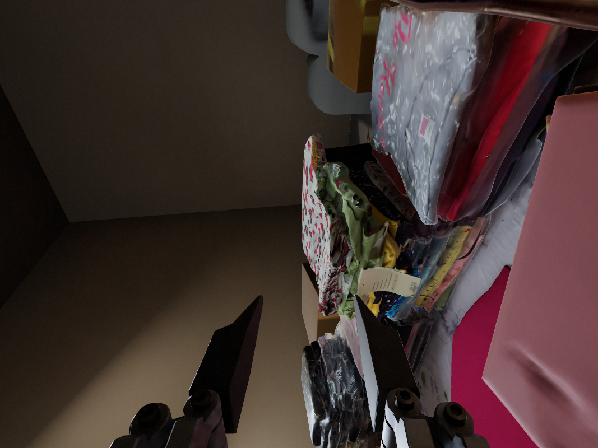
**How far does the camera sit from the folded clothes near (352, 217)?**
46.5 cm

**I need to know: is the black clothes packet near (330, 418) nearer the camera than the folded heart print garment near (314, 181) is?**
no

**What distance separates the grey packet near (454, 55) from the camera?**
29.3 cm

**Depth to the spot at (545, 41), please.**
24.9 cm

